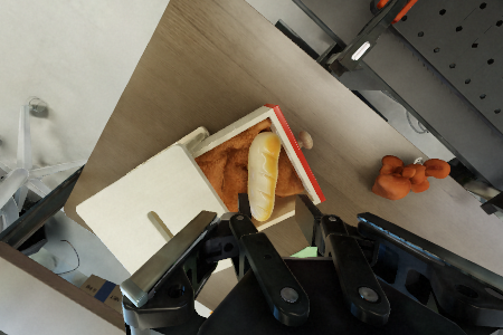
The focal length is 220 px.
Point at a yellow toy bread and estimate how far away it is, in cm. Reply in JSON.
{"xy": [263, 175], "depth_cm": 22.3}
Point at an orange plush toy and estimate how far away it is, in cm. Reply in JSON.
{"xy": [397, 175], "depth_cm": 26.9}
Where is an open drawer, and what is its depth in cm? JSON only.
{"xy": [313, 189], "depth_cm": 22.6}
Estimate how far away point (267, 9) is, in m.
0.859
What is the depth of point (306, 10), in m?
0.249
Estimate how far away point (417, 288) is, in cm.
10.0
